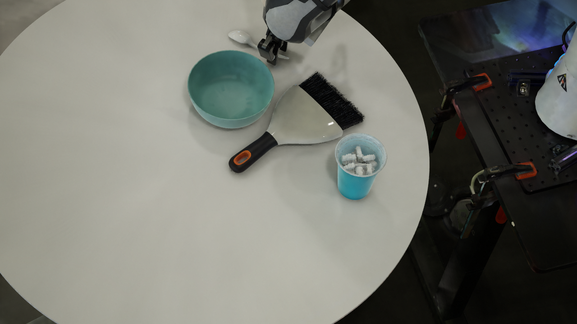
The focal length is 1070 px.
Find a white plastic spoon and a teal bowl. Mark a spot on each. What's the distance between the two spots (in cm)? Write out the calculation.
White plastic spoon: pixel (243, 39), depth ≈ 222.5 cm
Teal bowl: pixel (232, 87), depth ≈ 217.1 cm
Offset in the image plane ≈ 10.6 cm
Depth offset = 222.5 − 217.1 = 5.4 cm
Total distance = √(offset in the image plane² + depth offset²) = √(10.6² + 5.4²) = 11.9 cm
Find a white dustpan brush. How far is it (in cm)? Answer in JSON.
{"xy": [314, 114], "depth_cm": 211.7}
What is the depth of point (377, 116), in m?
2.165
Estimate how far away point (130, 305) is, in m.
1.909
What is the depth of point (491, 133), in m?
2.064
